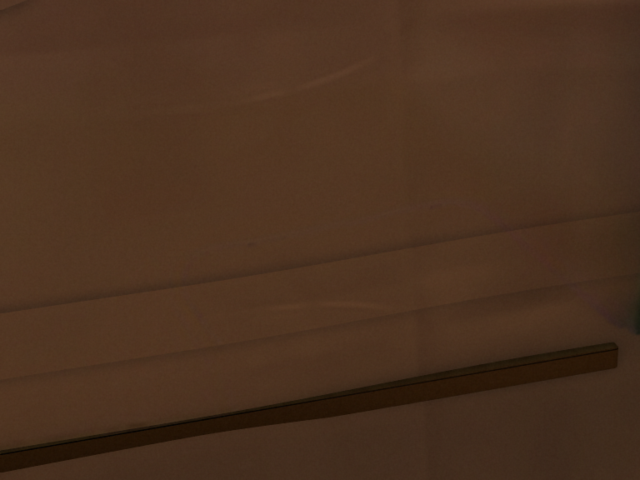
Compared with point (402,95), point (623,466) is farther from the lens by 13.9 cm.
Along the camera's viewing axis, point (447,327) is 77.4 cm out.
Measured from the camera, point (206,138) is 68.0 cm away.
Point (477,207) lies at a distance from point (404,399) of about 15.2 cm.
